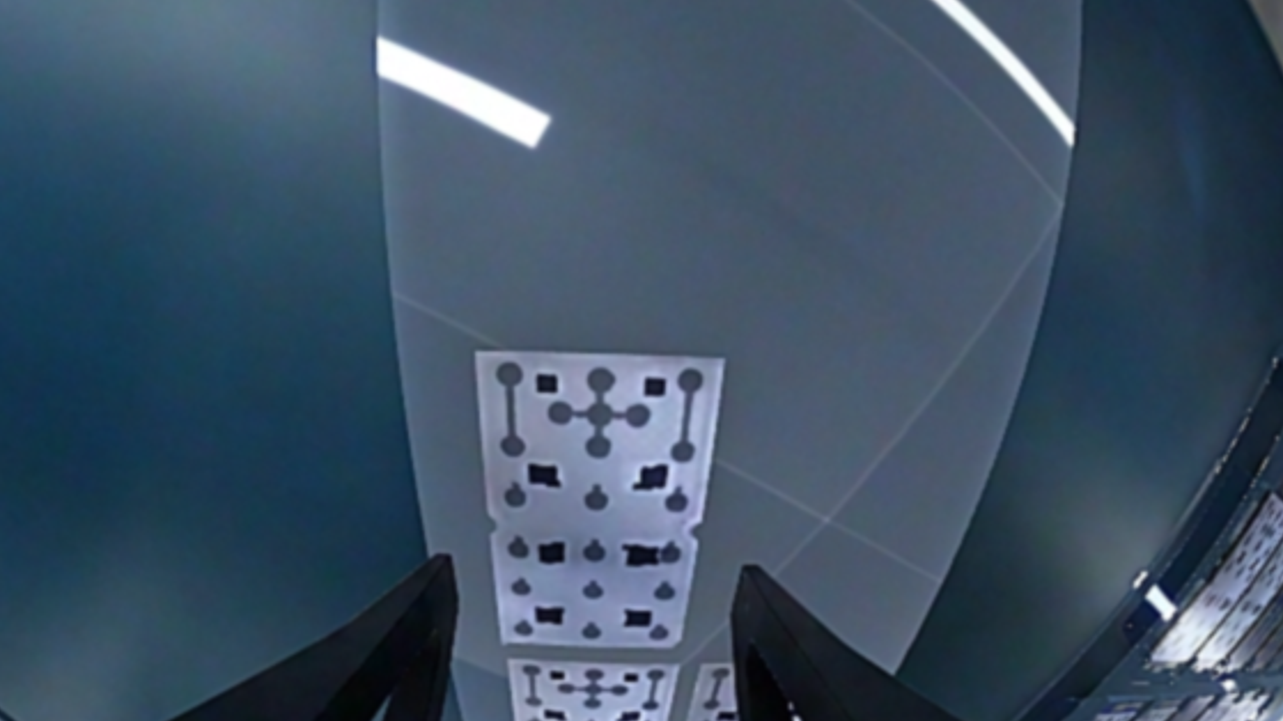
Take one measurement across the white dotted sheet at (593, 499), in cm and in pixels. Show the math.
Physical size ≈ 4.4 cm
Endpoints: (486, 497), (704, 503)
Apparent size = sqrt((704 - 486)^2 + (503 - 497)^2) = 218 px
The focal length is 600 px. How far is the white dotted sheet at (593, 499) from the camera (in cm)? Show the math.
Depth = focal length * physical size / apparent size = 600 * 4.4 / 218 = 12.1 cm
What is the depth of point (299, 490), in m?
0.126
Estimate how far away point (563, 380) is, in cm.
10.6
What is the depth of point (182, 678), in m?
0.173
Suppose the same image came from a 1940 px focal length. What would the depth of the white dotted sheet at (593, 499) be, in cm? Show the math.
Depth = focal length * physical size / apparent size = 1940 * 4.4 / 218 = 39.2 cm
